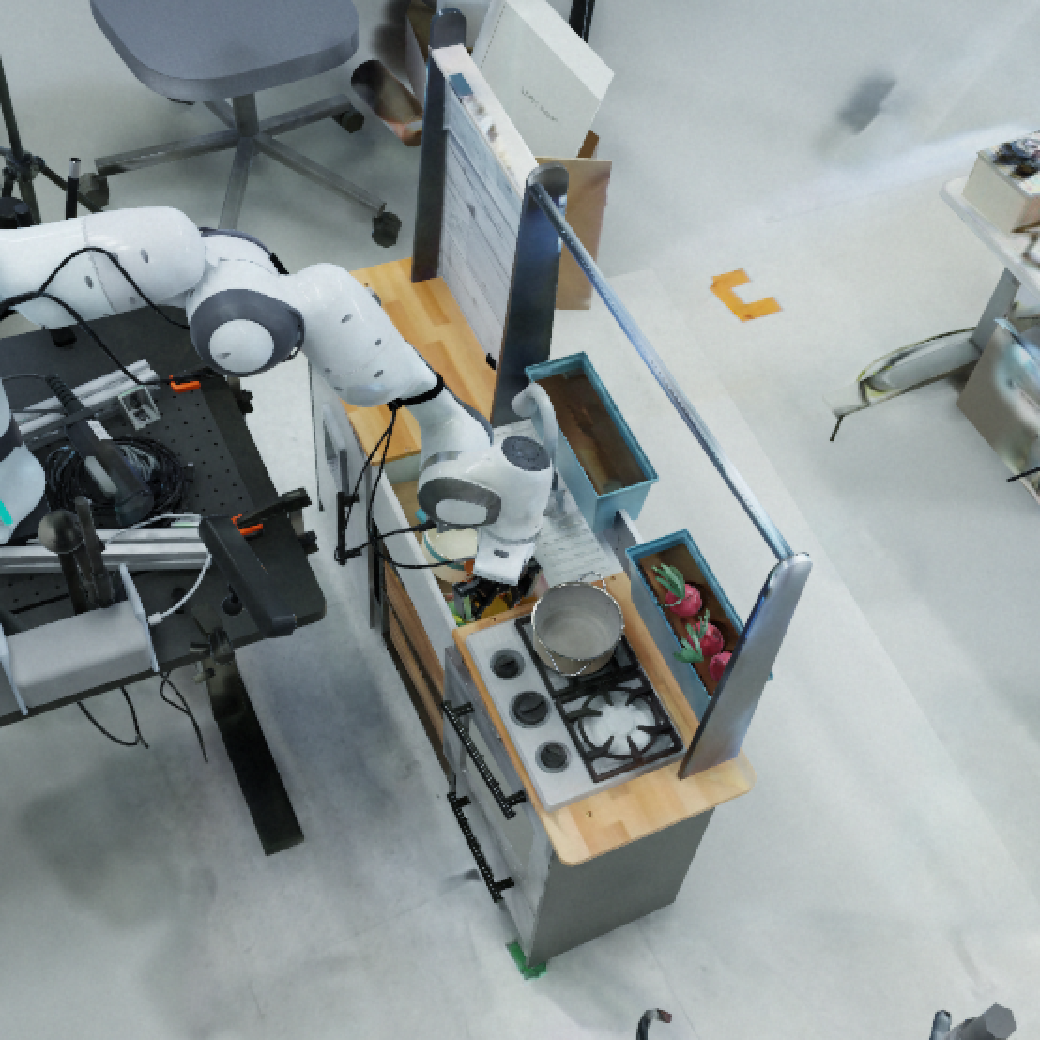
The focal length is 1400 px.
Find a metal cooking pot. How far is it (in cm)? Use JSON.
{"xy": [567, 635], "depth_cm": 200.4}
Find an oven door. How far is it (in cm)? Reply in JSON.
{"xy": [492, 764], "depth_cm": 210.3}
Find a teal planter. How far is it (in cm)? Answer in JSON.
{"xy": [586, 430], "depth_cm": 208.5}
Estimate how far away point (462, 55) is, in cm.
202.5
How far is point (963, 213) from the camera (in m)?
2.738
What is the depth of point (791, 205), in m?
3.550
